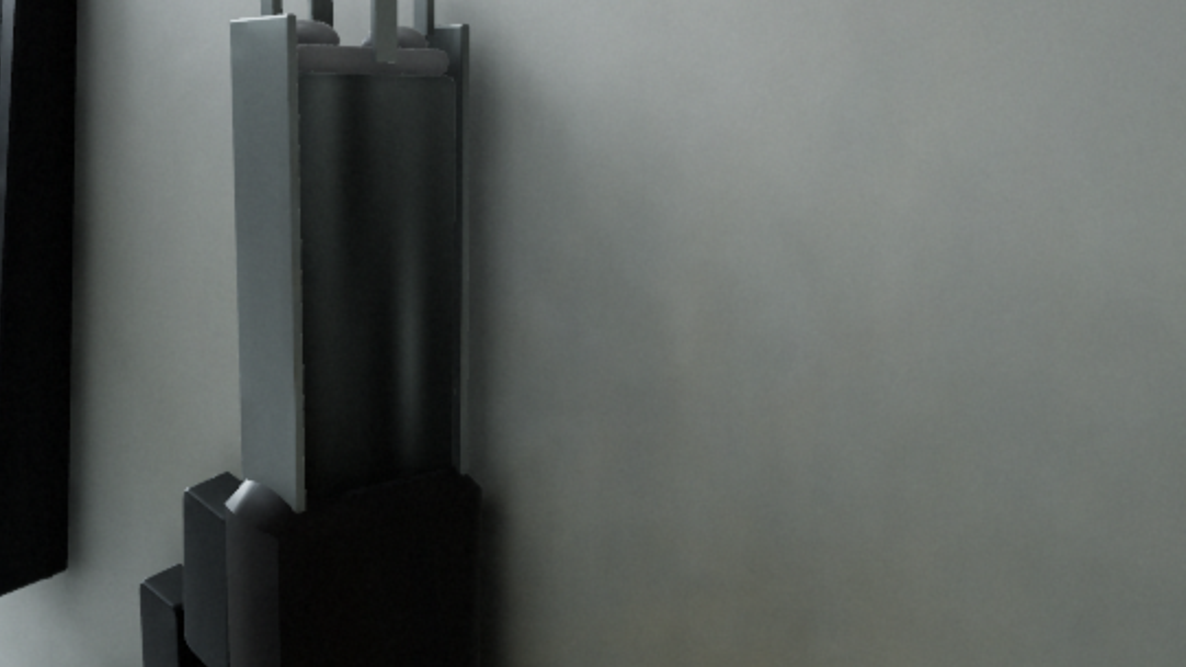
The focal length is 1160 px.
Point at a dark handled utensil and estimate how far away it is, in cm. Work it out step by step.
Location: (391, 635)
Edges: (241, 479), (472, 479)
Apparent span = 472 − 241 = 231 px
Real span ≈ 2.4 cm
Distance = focal length × real span ÷ apparent span = 1160 × 2.4 ÷ 231 = 12.1 cm
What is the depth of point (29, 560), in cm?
23.8
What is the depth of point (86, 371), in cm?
22.5
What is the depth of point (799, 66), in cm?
8.7
